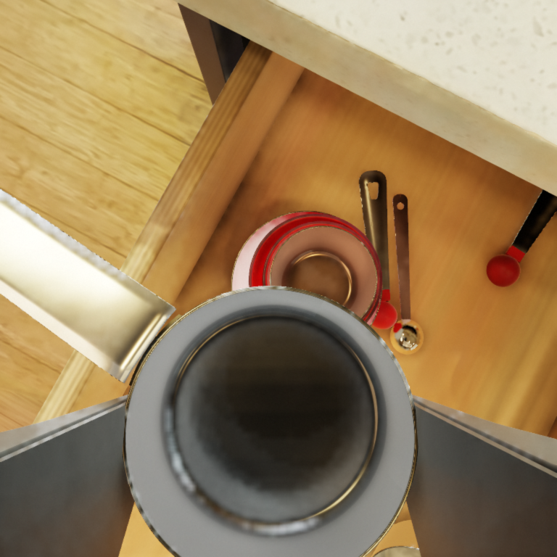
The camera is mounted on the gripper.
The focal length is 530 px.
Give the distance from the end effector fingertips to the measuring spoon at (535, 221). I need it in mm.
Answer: 279 mm.
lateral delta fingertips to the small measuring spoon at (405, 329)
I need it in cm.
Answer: 8.0 cm right.
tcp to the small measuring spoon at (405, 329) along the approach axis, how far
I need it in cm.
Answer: 16.3 cm.
